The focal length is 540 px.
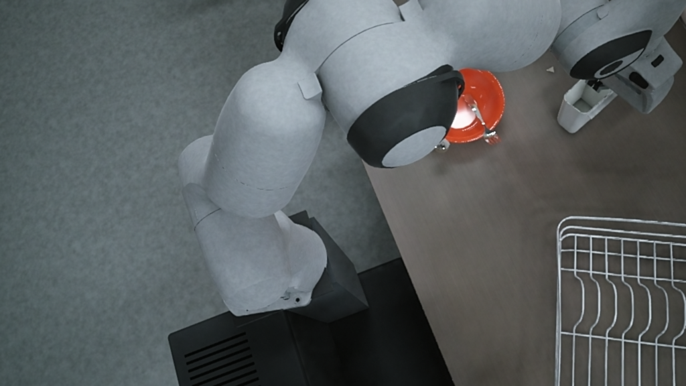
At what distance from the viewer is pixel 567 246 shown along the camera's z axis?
100.4 centimetres

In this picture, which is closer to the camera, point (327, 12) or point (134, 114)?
point (327, 12)

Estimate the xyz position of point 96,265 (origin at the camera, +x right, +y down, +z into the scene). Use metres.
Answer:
(-0.883, 0.261, 1.948)

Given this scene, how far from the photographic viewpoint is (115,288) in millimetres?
1912

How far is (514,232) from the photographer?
102.6 cm

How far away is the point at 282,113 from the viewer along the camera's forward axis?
1.638 feet

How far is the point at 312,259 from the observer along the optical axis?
0.996 m

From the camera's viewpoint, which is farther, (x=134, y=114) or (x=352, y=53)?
(x=134, y=114)

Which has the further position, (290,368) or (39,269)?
(39,269)

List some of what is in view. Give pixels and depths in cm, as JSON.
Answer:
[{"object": "silver utensil", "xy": [489, 133], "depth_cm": 102.6}, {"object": "white wire dish rack", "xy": [671, 259], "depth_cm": 94.7}]

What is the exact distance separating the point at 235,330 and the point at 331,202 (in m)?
0.800

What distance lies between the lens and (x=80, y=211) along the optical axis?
79.58 inches

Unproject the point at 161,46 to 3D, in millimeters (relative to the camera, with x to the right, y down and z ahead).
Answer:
(-727, -587, 2177)

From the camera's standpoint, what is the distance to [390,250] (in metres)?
1.801

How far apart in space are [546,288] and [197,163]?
0.663 m

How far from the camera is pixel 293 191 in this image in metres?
0.615

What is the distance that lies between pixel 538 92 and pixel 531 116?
0.054 meters

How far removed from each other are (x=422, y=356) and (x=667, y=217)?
79.5cm
